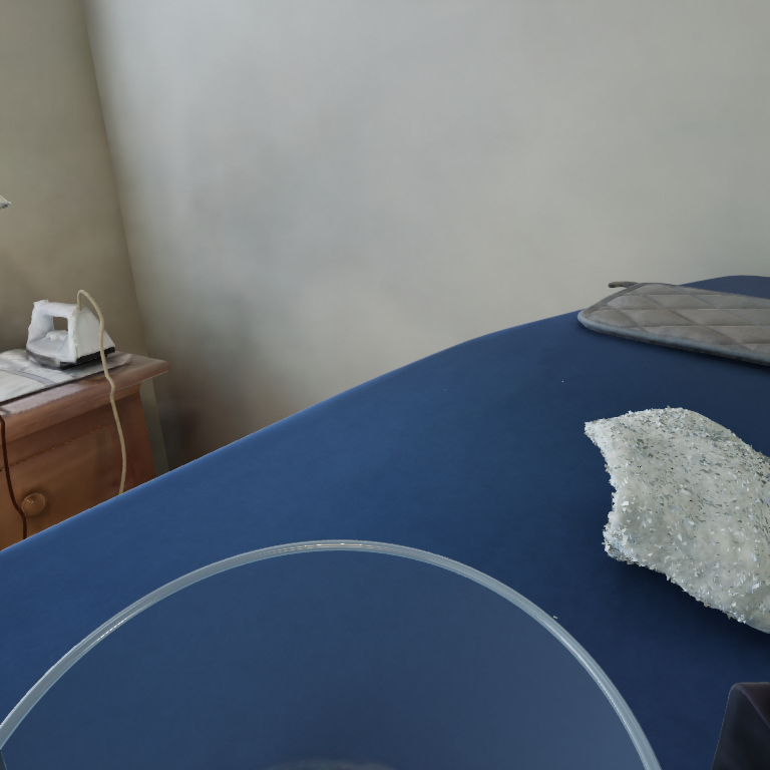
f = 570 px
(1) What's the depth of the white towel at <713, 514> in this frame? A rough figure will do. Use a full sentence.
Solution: The distance between the lens and the white towel is 19 cm.
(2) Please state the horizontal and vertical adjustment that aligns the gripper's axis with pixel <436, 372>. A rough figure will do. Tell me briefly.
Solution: It's 4 cm to the right and 7 cm down.
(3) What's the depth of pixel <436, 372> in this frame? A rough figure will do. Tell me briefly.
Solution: The distance between the lens and pixel <436, 372> is 42 cm.
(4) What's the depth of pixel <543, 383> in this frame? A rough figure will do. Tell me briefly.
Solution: The distance between the lens and pixel <543, 383> is 40 cm.
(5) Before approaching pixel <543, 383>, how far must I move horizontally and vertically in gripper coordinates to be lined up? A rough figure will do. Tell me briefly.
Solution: Move 12 cm to the right and 7 cm down.
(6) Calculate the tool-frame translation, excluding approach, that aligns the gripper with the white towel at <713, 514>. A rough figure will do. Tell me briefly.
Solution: Move 12 cm to the right and 4 cm down.
